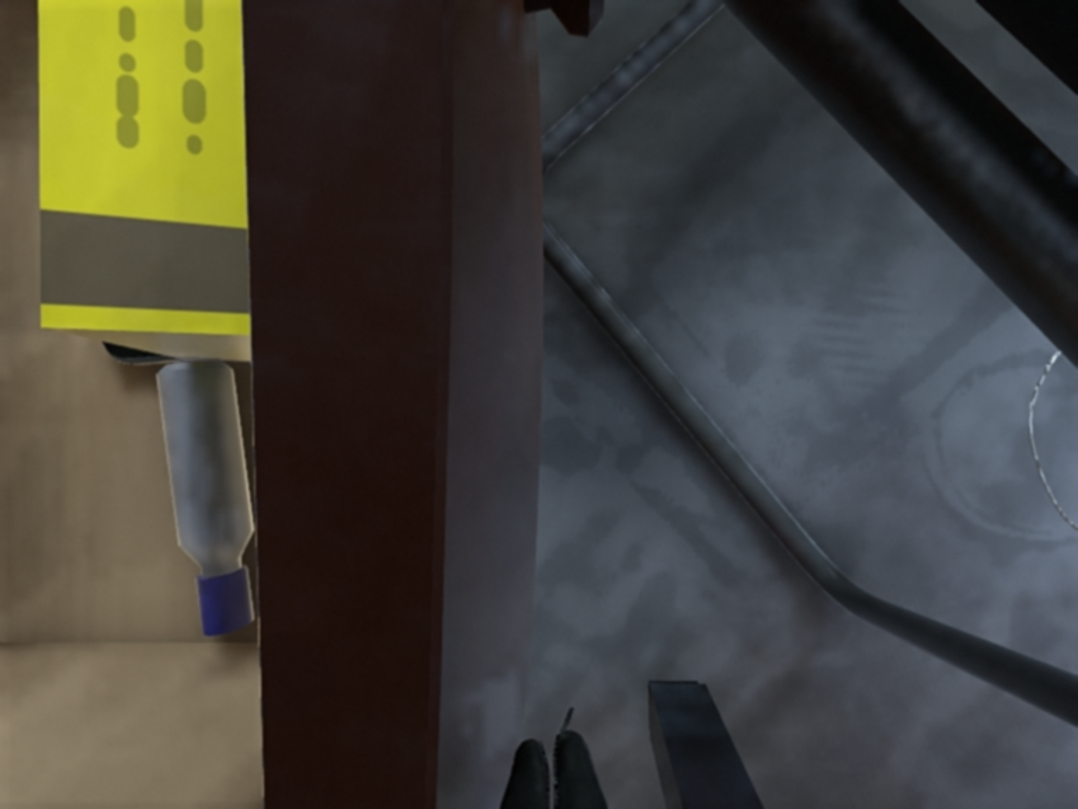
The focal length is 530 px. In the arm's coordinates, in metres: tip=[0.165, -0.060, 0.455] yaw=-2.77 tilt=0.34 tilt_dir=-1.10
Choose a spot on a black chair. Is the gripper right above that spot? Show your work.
Black chair: pixel (1008, 238)
Spot straight below the gripper: (566, 461)
Error right in the image: about 0.097 m
Error up in the image: about 0.093 m
Image right, in the arm's axes = (cos(yaw), sin(yaw)) = (cos(-2.77), sin(-2.77)) = (-0.932, -0.363)
Image up, in the arm's axes = (-sin(yaw), cos(yaw)) = (0.363, -0.932)
Move = error right * image right + error up * image up = 0.097 * (-0.932, -0.363) + 0.093 * (0.363, -0.932) = (-0.057, -0.122) m
Goal = tip + move = (0.165, -0.060) + (-0.057, -0.122) = (0.108, -0.182) m
Distance to move = sqrt((-0.057)^2 + (-0.122)^2) = 0.135 m
Lined up (within 0.02 m)? 0.135 >= 0.02, so no
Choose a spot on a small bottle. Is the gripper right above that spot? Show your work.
Small bottle: pixel (194, 399)
Spot straight below the gripper: (566, 461)
Error right in the image: about -0.139 m
Error up in the image: about 0.061 m
Image right, in the arm's axes = (cos(yaw), sin(yaw)) = (cos(-2.77), sin(-2.77)) = (-0.932, -0.363)
Image up, in the arm's axes = (-sin(yaw), cos(yaw)) = (0.363, -0.932)
Move = error right * image right + error up * image up = -0.139 * (-0.932, -0.363) + 0.061 * (0.363, -0.932) = (0.152, -0.006) m
Goal = tip + move = (0.165, -0.060) + (0.152, -0.006) = (0.317, -0.066) m
Distance to move = sqrt(0.152^2 + (-0.006)^2) = 0.152 m
Lined up (within 0.02 m)? 0.152 >= 0.02, so no
